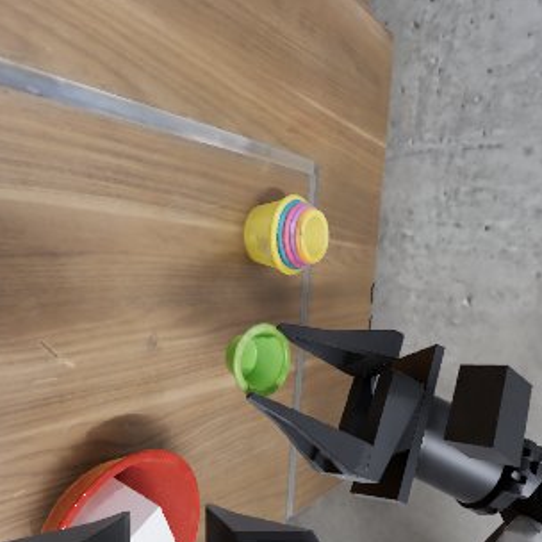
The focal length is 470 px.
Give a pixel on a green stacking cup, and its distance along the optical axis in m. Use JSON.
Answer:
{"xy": [252, 366], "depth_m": 0.353}

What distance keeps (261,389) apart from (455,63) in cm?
67.2

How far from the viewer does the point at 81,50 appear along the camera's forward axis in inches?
13.26

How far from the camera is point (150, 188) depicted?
15.98 inches

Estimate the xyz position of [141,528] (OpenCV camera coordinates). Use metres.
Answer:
(-0.101, 0.192, 0.333)

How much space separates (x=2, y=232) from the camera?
0.967ft

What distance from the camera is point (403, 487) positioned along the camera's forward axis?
0.951 ft

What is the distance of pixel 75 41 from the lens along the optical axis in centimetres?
33.3

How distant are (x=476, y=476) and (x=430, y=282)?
511mm

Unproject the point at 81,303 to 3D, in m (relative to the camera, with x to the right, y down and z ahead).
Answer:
(-0.157, 0.027, 0.353)

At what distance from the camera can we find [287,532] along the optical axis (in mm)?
105

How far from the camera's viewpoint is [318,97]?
637 mm

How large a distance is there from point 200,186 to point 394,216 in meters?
0.457

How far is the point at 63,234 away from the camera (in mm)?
335
